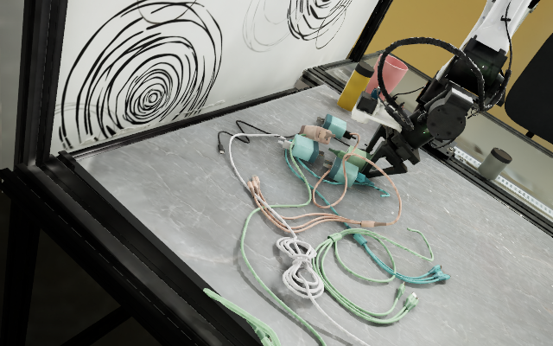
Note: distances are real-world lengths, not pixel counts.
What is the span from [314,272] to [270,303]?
7.5 centimetres

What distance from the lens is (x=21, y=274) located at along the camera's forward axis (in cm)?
69.1

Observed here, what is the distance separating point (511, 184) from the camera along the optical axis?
1079mm

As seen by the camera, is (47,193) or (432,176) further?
(432,176)

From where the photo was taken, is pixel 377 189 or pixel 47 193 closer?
pixel 47 193

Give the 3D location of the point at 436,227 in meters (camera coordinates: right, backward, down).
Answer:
(0.287, -0.803, 0.097)

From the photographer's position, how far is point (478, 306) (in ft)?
2.197

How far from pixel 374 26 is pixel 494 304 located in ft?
2.877

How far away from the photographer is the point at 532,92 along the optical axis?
2246mm

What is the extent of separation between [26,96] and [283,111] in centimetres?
50.1

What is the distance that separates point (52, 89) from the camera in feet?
1.726

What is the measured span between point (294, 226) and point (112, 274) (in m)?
0.260

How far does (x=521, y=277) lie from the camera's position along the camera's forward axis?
0.782 metres

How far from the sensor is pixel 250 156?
74.5 centimetres

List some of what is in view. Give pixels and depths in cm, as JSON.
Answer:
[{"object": "white coiled cable", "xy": [294, 268], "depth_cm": 55.7}, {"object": "teal plug", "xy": [338, 168], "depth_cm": 77.5}, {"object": "orange-tan cable", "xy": [339, 218], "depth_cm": 69.7}, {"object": "green cable", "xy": [265, 337], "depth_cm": 47.5}]

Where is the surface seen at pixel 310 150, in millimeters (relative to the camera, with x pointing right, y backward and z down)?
(60, -788, -40)

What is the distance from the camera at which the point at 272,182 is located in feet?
2.338

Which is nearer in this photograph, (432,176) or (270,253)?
(270,253)
